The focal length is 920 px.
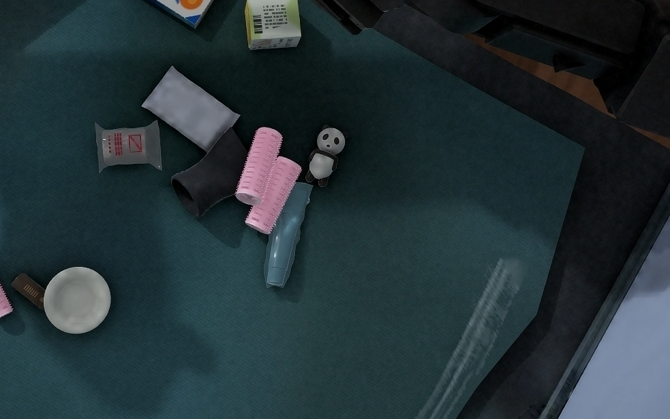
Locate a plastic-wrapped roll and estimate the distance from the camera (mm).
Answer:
[131, 144], 924 mm

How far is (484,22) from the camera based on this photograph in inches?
28.56

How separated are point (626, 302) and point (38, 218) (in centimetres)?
62.7

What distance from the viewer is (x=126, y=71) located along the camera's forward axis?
96.3 centimetres

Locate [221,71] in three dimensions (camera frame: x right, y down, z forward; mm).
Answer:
(-121, -147, 978)

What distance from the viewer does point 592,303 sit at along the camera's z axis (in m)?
1.02

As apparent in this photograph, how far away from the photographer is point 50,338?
0.93 meters

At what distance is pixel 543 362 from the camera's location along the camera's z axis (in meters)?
1.01

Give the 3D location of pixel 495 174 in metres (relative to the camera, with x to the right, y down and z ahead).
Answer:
(0.176, -0.038, 1.008)

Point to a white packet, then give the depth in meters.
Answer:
(201,111), 0.956 meters

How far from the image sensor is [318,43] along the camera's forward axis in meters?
1.00

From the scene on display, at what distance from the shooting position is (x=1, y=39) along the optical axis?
0.95 metres

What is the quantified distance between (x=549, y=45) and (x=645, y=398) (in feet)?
1.16

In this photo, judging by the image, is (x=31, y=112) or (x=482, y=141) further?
(x=482, y=141)

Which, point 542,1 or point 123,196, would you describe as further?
point 123,196

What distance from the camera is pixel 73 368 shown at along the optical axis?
935 millimetres

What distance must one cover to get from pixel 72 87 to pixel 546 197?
520 mm

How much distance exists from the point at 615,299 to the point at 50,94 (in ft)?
2.11
